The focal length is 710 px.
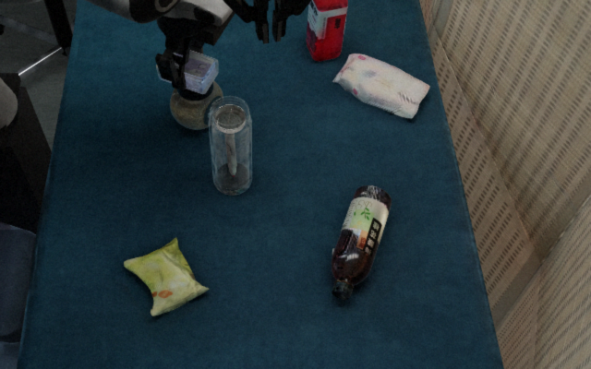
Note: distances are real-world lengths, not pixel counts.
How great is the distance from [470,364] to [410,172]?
35.4 centimetres

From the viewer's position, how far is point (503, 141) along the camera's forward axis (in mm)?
1475

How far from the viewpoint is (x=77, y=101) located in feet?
4.30

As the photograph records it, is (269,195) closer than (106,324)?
No

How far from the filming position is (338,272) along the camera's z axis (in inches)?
42.89

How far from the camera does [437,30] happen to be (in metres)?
1.53

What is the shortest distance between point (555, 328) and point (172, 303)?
0.60 meters

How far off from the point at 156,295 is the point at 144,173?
0.24 metres

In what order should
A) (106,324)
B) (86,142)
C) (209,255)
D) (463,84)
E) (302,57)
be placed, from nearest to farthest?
(106,324)
(209,255)
(86,142)
(302,57)
(463,84)

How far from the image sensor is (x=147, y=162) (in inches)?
48.83

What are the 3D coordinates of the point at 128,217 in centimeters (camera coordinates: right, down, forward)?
(-27.5, 5.4, 117.8)

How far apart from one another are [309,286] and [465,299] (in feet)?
0.81

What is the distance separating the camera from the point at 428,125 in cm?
131.5

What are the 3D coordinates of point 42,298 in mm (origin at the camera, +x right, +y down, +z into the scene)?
(-388, 175, 1091)

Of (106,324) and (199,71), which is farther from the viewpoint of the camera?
(199,71)

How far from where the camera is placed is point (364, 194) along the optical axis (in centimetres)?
115.2

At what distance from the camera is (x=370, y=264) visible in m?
1.10
